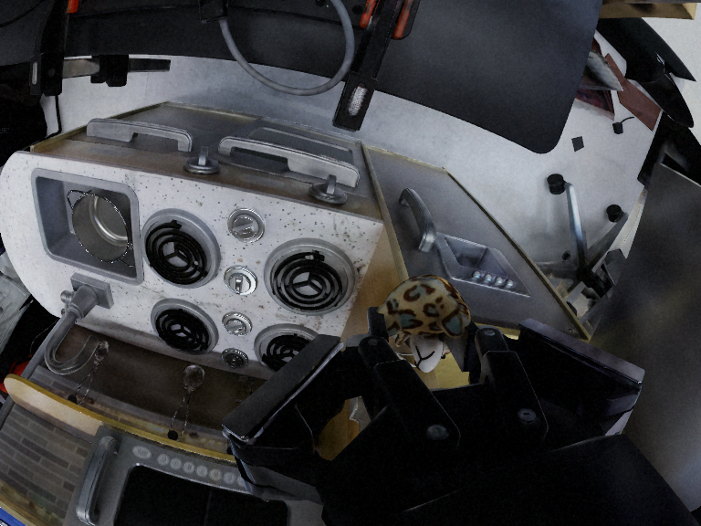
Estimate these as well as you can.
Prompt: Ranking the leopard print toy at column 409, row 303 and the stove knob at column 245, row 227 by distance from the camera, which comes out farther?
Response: The stove knob

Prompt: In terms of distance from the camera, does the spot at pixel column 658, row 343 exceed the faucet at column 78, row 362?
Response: No

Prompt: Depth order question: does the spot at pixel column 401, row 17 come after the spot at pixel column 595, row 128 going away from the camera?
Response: No

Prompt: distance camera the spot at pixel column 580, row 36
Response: Around 17.1 cm

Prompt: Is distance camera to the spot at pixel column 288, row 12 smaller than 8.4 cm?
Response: No

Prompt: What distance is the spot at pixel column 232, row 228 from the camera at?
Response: Around 41.2 cm

